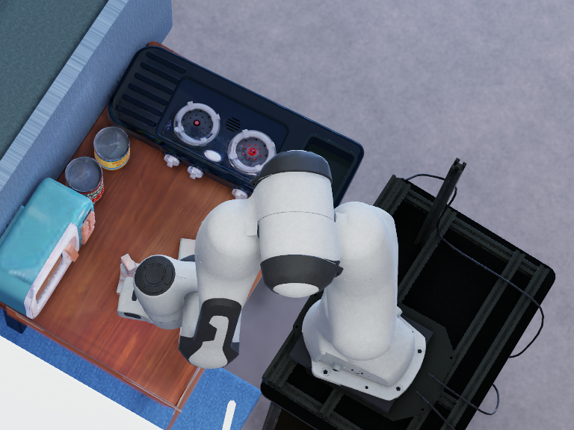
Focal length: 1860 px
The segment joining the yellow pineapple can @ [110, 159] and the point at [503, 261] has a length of 0.76 meters.
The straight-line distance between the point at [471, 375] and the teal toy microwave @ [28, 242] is 0.85 meters.
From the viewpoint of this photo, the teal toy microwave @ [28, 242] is 3.22 meters away.
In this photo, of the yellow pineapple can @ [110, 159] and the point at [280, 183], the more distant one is the yellow pineapple can @ [110, 159].
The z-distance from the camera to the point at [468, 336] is 3.40 meters.
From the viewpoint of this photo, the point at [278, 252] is 2.67 meters away.
